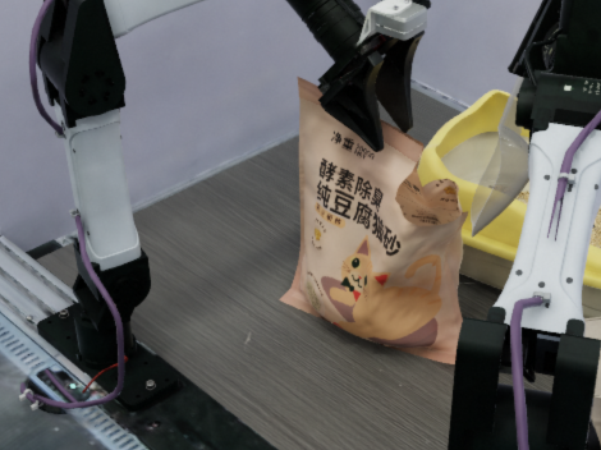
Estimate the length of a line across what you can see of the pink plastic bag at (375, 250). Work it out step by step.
Real size: about 26.5 cm
Edges: (368, 339), (386, 121)
Apparent size = sqrt((386 - 368)^2 + (339 - 121)^2) = 219 px
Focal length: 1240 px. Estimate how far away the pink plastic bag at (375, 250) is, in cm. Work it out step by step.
Depth = focal length * real size / apparent size = 1240 * 26.5 / 219 = 150.0 cm
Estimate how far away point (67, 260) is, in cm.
163.2
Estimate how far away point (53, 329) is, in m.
1.485
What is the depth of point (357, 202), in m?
1.434
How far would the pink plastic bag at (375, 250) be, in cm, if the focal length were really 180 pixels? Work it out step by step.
Depth = focal length * real size / apparent size = 180 * 26.5 / 219 = 21.8 cm
